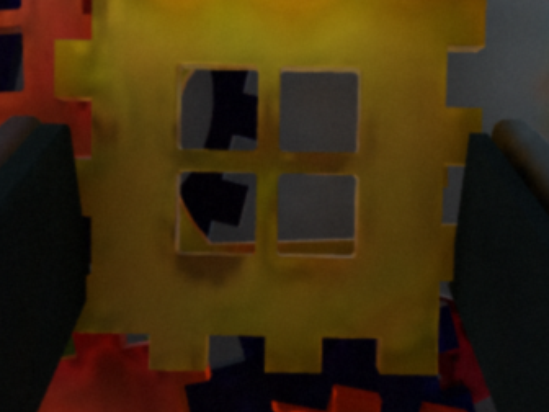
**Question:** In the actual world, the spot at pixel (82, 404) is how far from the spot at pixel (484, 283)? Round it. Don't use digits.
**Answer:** six centimetres

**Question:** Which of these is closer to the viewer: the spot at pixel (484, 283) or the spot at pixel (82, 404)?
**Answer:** the spot at pixel (484, 283)

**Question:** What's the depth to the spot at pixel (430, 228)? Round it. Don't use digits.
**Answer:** eight centimetres

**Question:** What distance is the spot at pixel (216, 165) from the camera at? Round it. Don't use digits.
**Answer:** eight centimetres

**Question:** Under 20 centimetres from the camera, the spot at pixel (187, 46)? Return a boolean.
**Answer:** true

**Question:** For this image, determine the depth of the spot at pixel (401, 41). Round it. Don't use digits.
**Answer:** eight centimetres

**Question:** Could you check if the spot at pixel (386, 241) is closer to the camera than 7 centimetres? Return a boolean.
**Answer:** false

